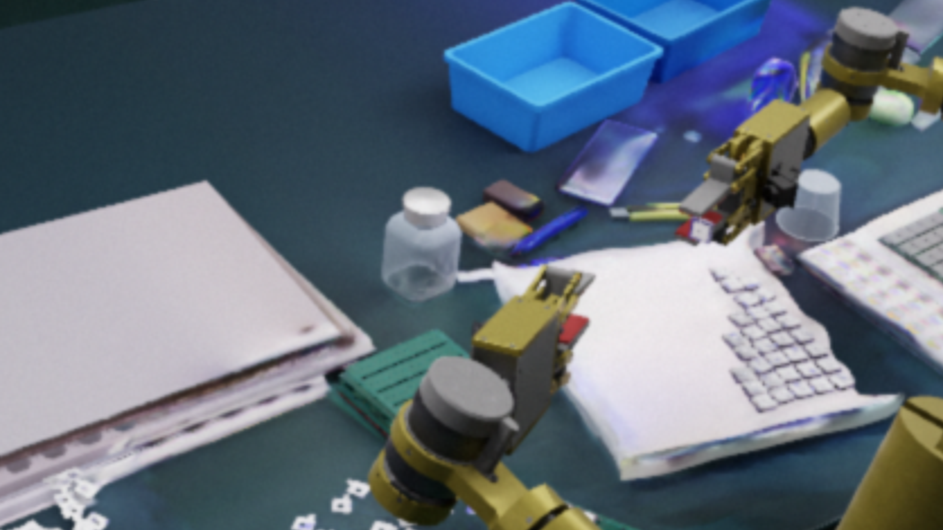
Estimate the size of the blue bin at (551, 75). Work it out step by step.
Actual span: about 26.3 cm
Opposite edges: (461, 112), (644, 39)
Span in the image = sqrt((644 - 461)^2 + (112 - 39)^2) = 197 px
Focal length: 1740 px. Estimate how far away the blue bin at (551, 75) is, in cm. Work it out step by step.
Depth = focal length * actual span / span in the image = 1740 * 26.3 / 197 = 232.3 cm
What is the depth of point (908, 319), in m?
1.908
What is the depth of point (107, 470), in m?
1.571
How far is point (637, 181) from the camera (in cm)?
209.2
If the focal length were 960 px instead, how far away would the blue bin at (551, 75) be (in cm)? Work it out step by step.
Depth = focal length * actual span / span in the image = 960 * 26.3 / 197 = 128.2 cm
